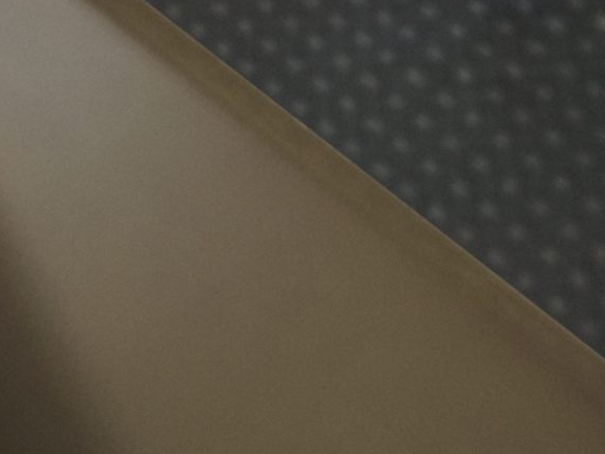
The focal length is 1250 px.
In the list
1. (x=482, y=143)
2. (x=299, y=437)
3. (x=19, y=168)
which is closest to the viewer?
(x=299, y=437)

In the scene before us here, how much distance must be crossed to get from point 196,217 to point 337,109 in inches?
30.27

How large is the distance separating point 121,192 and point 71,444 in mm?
44

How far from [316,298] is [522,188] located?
2.456 feet

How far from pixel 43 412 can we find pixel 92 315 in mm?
18

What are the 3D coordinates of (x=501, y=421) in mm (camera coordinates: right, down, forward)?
(31, 31, 196)

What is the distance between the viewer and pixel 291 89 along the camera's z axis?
98.6cm

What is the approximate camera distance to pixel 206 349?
0.672ft

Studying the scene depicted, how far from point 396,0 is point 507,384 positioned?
2.738ft

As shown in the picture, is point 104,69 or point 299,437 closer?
point 299,437

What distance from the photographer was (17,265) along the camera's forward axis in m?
0.21

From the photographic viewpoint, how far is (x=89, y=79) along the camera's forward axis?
225 millimetres

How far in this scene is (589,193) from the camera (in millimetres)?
928

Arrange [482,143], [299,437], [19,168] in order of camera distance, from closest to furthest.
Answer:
[299,437]
[19,168]
[482,143]

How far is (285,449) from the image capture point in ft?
0.65

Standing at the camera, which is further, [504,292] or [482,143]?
[482,143]

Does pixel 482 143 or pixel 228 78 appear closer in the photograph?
pixel 228 78

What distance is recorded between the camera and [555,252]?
3.002 ft

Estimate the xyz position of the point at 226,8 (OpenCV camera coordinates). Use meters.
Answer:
(-0.062, -0.178, 1.020)

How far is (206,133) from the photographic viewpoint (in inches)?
8.62

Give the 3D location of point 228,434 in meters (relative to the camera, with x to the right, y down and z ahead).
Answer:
(-0.012, 0.033, 0.199)

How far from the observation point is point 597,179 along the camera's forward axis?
3.058 ft

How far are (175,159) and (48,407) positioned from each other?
0.158ft
